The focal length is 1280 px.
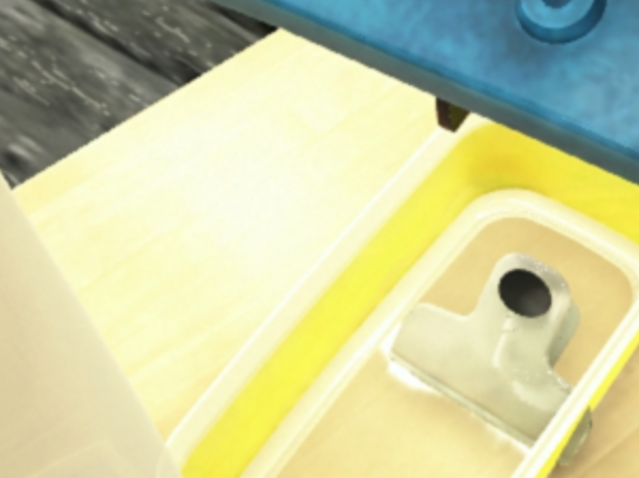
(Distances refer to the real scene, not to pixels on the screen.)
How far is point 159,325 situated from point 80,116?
140.8 cm

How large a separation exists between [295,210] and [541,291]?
0.144 metres

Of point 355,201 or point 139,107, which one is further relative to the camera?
point 139,107

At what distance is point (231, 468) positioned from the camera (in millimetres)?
521

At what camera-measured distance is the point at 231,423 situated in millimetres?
506

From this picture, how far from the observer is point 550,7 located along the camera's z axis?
234mm

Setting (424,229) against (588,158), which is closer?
(588,158)

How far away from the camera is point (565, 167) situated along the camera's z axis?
22.19 inches

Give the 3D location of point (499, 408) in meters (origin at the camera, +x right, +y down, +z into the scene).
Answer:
(0.073, 0.069, 0.518)

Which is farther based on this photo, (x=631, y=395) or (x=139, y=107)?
(x=139, y=107)

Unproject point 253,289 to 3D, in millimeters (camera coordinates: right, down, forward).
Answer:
(-30, 23, 588)

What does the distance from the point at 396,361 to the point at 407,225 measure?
5.9 centimetres

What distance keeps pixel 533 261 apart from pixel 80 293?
0.700 feet

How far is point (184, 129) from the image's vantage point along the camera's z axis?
0.645 m

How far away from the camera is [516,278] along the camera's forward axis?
0.516 m

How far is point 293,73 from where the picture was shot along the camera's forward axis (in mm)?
658

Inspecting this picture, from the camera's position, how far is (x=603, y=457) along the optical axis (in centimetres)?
52.2

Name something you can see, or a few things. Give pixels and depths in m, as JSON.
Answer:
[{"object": "bag clip", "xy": [462, 365], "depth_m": 0.526}]
